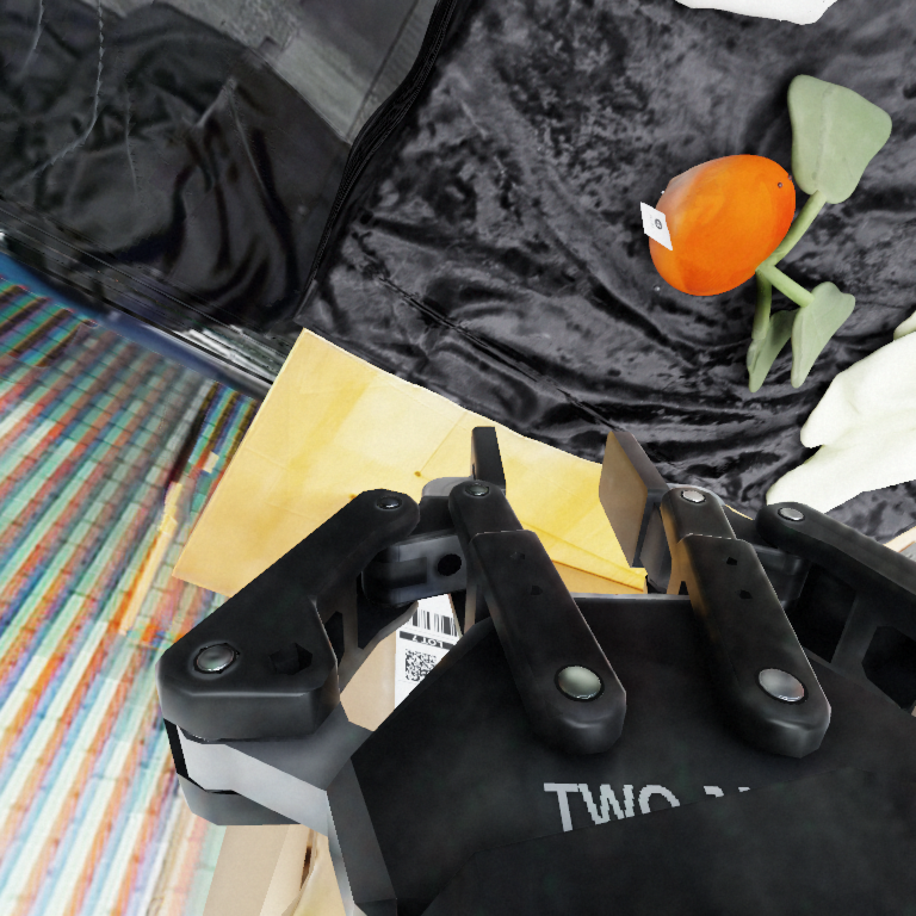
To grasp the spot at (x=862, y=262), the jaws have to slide right.
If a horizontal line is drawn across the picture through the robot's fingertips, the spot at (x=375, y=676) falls below it.
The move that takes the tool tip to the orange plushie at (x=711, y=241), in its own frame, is 116 mm right, 41 mm up and 197 mm forward.
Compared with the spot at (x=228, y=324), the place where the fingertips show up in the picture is lower.
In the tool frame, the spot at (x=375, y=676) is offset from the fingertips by 78 mm left, 212 mm down and 127 mm forward.
